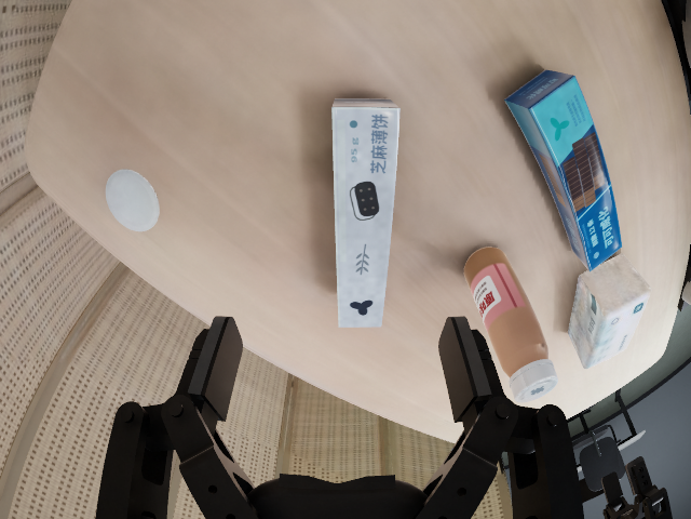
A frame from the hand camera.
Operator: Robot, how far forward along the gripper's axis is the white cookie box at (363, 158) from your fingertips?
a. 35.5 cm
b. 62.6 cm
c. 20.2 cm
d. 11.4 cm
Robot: d
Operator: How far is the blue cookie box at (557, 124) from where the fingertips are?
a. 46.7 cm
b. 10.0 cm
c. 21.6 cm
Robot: c
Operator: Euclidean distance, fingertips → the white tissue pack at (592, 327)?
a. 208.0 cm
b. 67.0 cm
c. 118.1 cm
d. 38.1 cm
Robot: d
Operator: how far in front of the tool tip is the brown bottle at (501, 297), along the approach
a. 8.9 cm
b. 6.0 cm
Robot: a
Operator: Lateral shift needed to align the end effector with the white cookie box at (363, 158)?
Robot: 1.4 cm right
